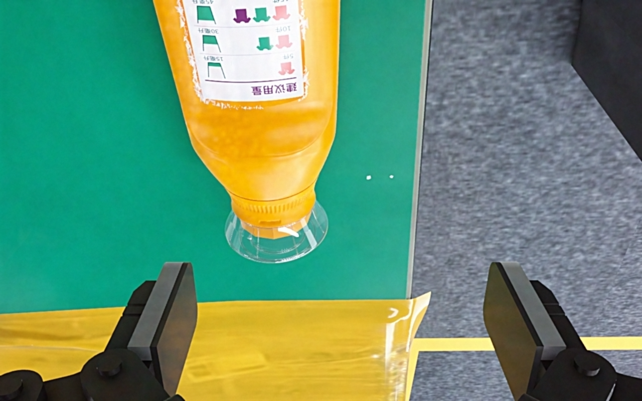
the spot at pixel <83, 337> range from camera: 18.5in.
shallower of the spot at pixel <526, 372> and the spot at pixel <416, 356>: The spot at pixel <526, 372>.
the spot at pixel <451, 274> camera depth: 56.8in.
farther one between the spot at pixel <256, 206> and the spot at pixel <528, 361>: The spot at pixel <256, 206>.
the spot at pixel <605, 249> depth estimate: 54.2in.
